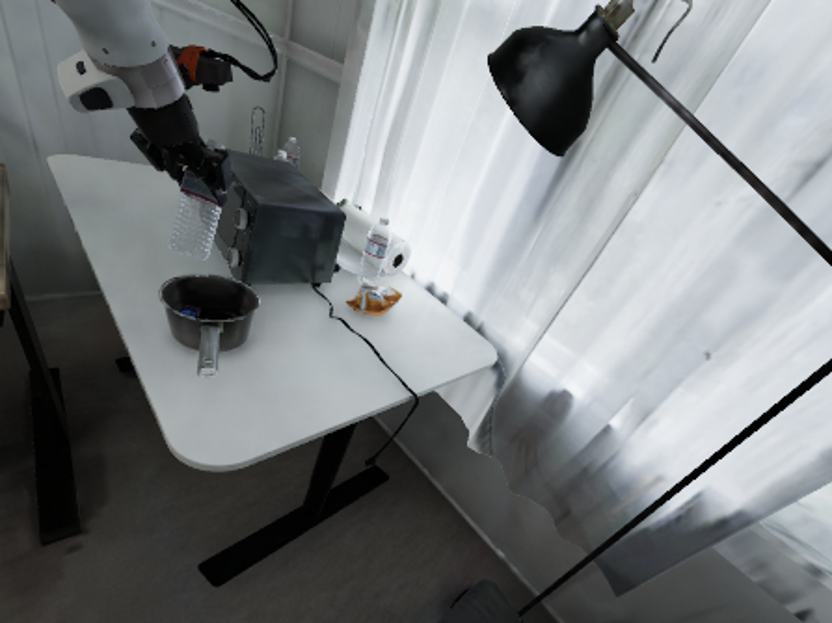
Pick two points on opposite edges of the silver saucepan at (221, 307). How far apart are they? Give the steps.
True span ≈ 16.1 cm
Endpoints: (175, 339), (251, 288)
Apparent span = √((251 - 175)² + (339 - 288)²) = 92 px
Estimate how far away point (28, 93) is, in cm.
116.9
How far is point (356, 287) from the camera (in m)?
1.007
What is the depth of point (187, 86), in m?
0.475
